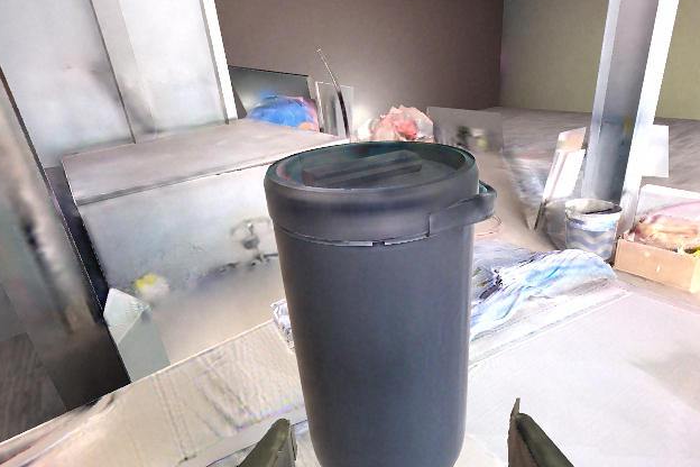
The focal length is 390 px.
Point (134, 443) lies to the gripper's left.
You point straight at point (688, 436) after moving 10 in to the right and 9 in down.
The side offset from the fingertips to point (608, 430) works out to 8 in to the right.
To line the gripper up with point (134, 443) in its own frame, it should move 9 in to the left and 10 in down.
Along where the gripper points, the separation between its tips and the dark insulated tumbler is 2 in.
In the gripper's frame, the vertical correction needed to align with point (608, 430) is 9 in down.
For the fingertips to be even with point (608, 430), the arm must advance 7 in.
